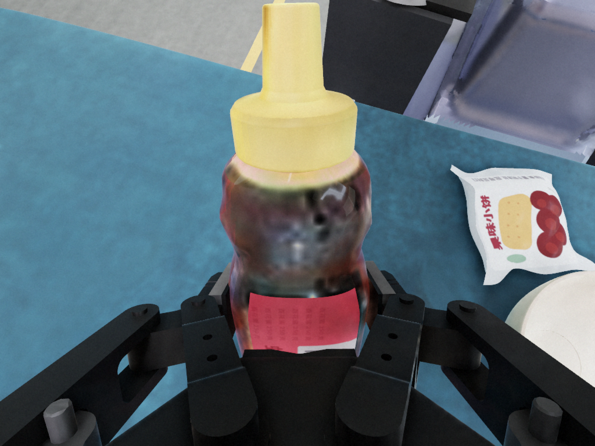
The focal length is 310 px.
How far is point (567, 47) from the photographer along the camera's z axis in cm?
34.7

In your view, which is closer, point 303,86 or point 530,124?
point 303,86

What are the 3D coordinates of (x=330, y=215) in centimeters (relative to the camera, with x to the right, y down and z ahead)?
(1.0, -0.2, 9.2)

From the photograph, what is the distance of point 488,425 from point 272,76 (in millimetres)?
113

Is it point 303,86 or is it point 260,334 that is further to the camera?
point 260,334

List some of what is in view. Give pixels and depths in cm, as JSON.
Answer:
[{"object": "white snack packet", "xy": [504, 213], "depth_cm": 24.4}]

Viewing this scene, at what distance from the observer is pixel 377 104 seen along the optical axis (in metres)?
0.484

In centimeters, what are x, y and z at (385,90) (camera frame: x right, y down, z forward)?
(12.9, -19.4, 45.5)

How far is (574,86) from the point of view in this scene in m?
0.386

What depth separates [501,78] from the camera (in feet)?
1.336

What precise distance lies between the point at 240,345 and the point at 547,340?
23.7 centimetres

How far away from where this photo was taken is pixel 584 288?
215 millimetres

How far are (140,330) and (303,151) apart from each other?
0.074m

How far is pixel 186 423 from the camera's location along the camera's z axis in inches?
2.50

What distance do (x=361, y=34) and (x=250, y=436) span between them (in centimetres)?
44.1

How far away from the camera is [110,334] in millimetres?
92

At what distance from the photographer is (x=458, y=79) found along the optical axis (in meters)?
0.458

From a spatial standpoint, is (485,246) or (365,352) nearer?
(365,352)
